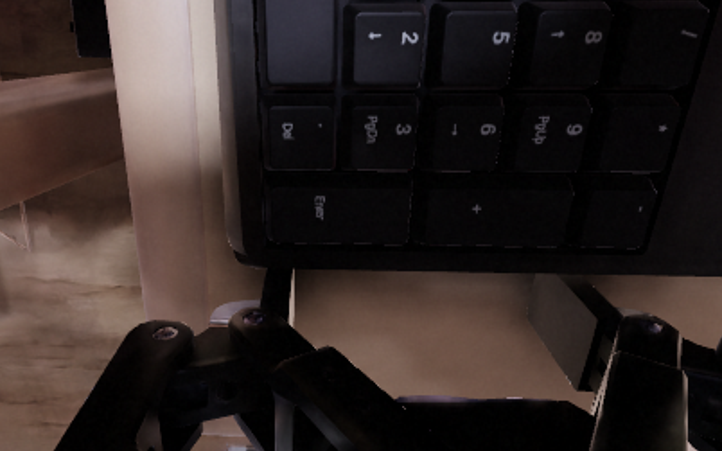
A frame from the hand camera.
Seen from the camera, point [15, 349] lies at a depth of 1.033 m.
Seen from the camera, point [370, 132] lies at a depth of 0.126 m.
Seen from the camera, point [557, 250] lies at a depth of 0.143 m.
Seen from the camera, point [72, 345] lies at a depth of 1.038 m.
